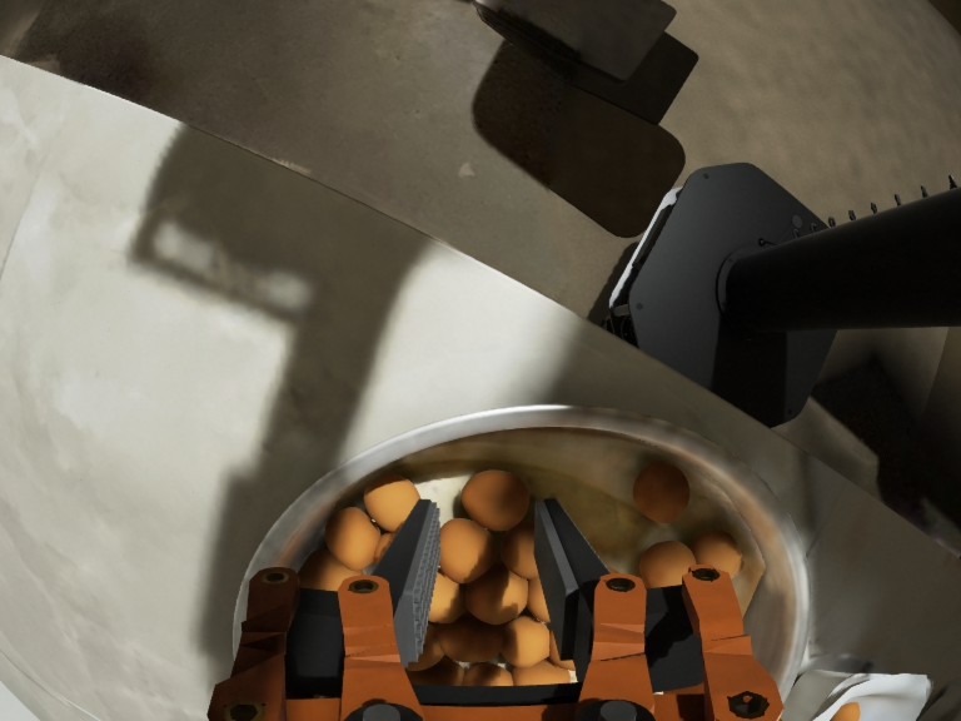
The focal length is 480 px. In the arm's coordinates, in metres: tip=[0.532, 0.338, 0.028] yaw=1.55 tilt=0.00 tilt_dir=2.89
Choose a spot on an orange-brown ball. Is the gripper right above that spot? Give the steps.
Orange-brown ball: pixel (487, 506)
Spot straight below the gripper: (486, 498)
Error right in the image ≈ 0.001 m
Error up in the image ≈ -0.003 m
Image right, in the arm's axes = (cos(yaw), sin(yaw)) = (cos(1.55), sin(1.55)) = (0.021, 1.000)
Image up, in the arm's axes = (-sin(yaw), cos(yaw)) = (-1.000, 0.021)
Move = error right · image right + error up · image up = 0.001 · (0.021, 1.000) + (-0.003) · (-1.000, 0.021) = (0.003, 0.001) m
Target = tip + move = (0.532, 0.338) + (0.003, 0.001) = (0.535, 0.339) m
Length of the move = √(0.003² + 0.001²) = 0.003 m
Lined up (within 0.02 m)? 0.003 < 0.02, so yes
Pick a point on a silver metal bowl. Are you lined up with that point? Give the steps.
Silver metal bowl: pixel (782, 616)
Spot straight below the gripper: (486, 498)
Error right in the image ≈ 0.144 m
Error up in the image ≈ -0.068 m
Image right, in the arm's axes = (cos(yaw), sin(yaw)) = (cos(1.55), sin(1.55)) = (0.021, 1.000)
Image up, in the arm's axes = (-sin(yaw), cos(yaw)) = (-1.000, 0.021)
Move = error right · image right + error up · image up = 0.144 · (0.021, 1.000) + (-0.068) · (-1.000, 0.021) = (0.071, 0.143) m
Target = tip + move = (0.532, 0.338) + (0.071, 0.143) = (0.603, 0.481) m
Length of the move = √(0.071² + 0.143²) = 0.160 m
Lined up (within 0.02 m)? 0.160 ≥ 0.02, so no
